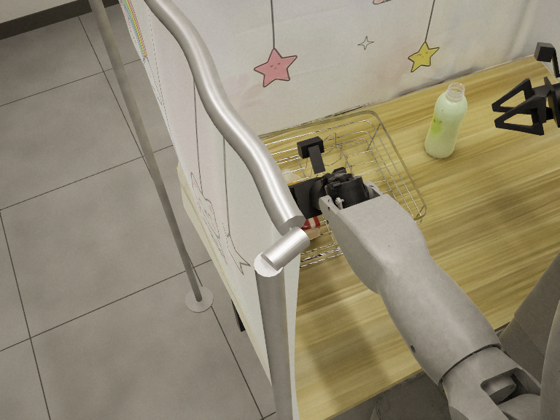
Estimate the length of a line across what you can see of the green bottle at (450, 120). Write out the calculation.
Actual size ≈ 6.5 cm
Edge pixels: (433, 115), (461, 124)
Apparent size = sqrt((461 - 433)^2 + (124 - 115)^2) = 29 px
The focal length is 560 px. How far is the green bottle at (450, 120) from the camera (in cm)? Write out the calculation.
Depth = focal length * actual size / apparent size = 560 * 6.5 / 29 = 125.5 cm
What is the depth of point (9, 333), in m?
1.930
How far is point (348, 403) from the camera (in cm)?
103.2
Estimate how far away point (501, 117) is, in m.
0.974
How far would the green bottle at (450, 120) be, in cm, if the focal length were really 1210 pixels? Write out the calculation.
Depth = focal length * actual size / apparent size = 1210 * 6.5 / 29 = 271.2 cm
